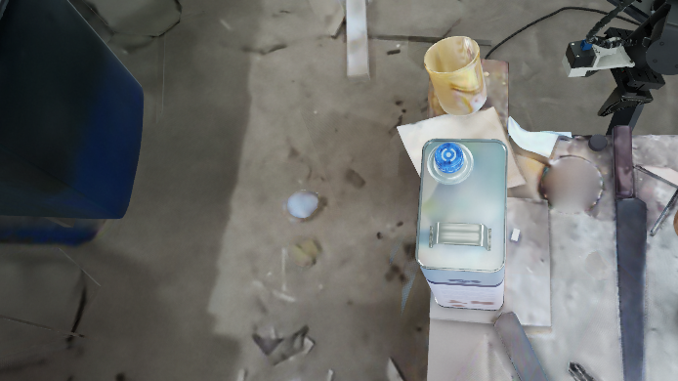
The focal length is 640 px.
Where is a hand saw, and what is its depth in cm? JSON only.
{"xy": [634, 314], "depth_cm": 101.8}
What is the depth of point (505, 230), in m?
0.808
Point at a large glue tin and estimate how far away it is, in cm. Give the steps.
Position in the image: (460, 272)
Opposite edges: (417, 222), (506, 225)
Size in the image = sqrt((506 - 417)^2 + (225 - 222)^2) = 89 px
Real size ≈ 11.4 cm
Distance = focal length * real size / size in the image = 640 * 11.4 / 89 = 82.0 cm
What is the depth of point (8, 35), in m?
1.758
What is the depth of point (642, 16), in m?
1.192
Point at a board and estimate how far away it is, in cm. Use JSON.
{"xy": [533, 260], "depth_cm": 107.5}
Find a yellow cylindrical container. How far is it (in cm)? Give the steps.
Position in the image: (459, 59)
Opposite edges: (448, 37), (462, 116)
Size in the image = sqrt((462 - 448)^2 + (116 - 37)^2) = 80 px
Real size ≈ 14.2 cm
Distance = focal length * real size / size in the image = 640 * 14.2 / 80 = 113.6 cm
